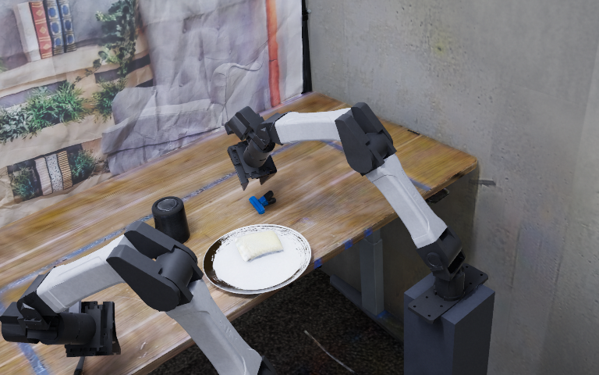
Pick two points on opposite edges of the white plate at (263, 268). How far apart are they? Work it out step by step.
Physical size ≈ 26.0 cm
Opposite edges: (203, 258), (310, 258)
Size in the image = 310 − 203 = 107 px
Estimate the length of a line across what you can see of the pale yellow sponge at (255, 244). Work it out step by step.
Physical size ≈ 10.5 cm
Opposite edges: (237, 251), (278, 237)
Size in the image = √((278 − 237)² + (251 − 237)²) = 43 px
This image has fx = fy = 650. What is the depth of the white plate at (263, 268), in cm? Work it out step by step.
Depth = focal length × physical size ÷ size in the image = 650 × 26.0 ÷ 107 = 157.9 cm
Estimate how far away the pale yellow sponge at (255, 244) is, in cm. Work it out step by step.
Depth = focal length × physical size ÷ size in the image = 650 × 10.5 ÷ 43 = 158.7 cm
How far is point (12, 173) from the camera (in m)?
1.747
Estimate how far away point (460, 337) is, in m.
1.394
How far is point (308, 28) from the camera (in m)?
2.281
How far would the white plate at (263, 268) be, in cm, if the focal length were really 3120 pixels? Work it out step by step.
Depth = focal length × physical size ÷ size in the image = 3120 × 26.0 ÷ 107 = 758.1 cm
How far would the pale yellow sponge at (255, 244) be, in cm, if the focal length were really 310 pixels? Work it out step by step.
Depth = focal length × physical size ÷ size in the image = 310 × 10.5 ÷ 43 = 75.7 cm
